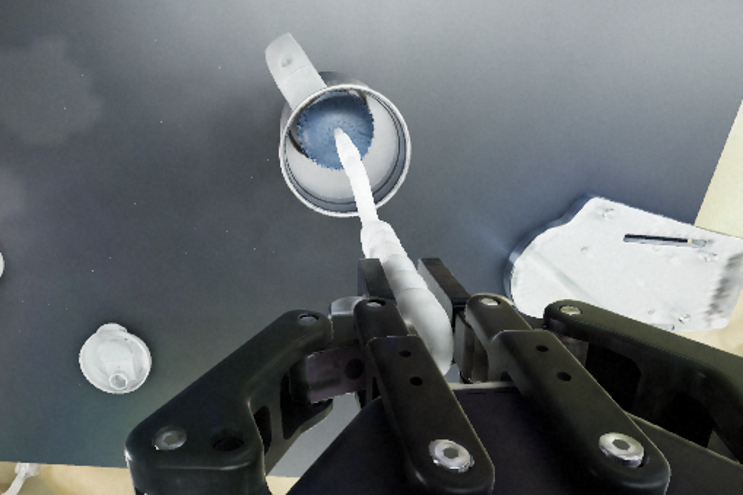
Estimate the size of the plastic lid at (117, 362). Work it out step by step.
Actual size ≈ 9.0 cm
Edges: (90, 336), (140, 385)
Size in pixels = √((140 - 90)² + (385 - 336)²) = 70 px
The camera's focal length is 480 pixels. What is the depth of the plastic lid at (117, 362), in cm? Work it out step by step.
Distance from the camera = focal length · actual size / size in pixels = 480 · 9.0 / 70 = 61.7 cm
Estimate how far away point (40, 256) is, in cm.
57.2
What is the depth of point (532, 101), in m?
0.515
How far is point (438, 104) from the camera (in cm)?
51.5
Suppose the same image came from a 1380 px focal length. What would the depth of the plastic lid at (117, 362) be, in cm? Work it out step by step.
Distance from the camera = focal length · actual size / size in pixels = 1380 · 9.0 / 70 = 177.4 cm
